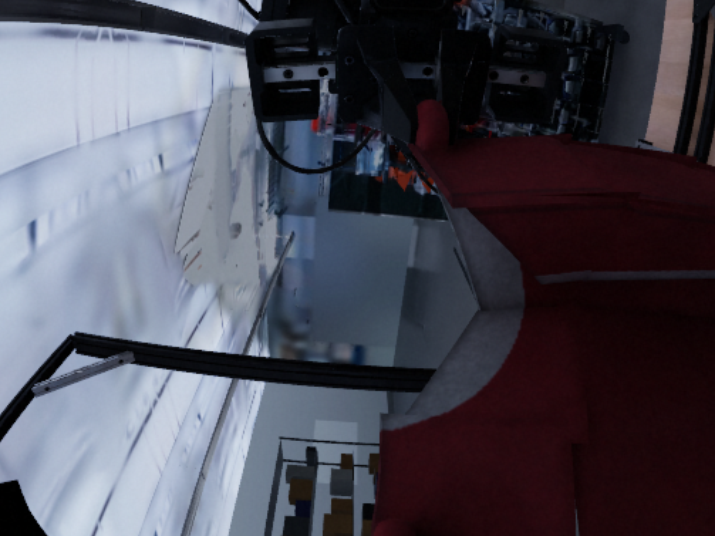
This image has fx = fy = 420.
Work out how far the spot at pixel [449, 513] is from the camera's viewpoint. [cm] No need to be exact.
11 centimetres

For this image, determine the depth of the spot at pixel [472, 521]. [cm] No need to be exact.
11 centimetres

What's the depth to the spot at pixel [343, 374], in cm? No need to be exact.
67 centimetres

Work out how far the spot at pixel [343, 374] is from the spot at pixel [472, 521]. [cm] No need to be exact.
57 centimetres

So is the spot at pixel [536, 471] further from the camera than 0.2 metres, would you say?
No

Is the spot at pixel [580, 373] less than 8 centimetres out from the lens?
No

